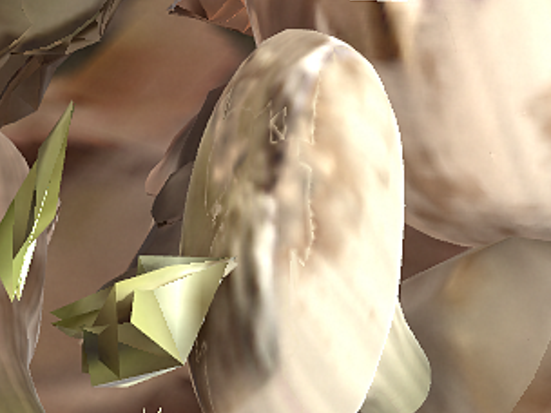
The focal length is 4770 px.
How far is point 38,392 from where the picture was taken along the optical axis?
0.553 metres

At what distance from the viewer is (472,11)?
469 millimetres

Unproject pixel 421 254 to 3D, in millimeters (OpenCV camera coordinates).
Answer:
(17, 6, 556)

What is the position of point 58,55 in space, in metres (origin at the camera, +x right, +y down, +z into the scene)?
(-0.025, -0.018, 0.557)

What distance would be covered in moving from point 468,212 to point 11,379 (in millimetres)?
50

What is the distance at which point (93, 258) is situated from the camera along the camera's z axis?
566 mm

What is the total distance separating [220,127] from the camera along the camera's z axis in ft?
1.475

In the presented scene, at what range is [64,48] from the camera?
0.537m

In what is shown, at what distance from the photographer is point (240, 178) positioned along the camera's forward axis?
445 millimetres

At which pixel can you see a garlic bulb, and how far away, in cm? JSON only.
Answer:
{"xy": [265, 366], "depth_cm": 44.4}

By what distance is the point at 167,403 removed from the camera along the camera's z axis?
548 millimetres

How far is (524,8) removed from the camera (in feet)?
1.539
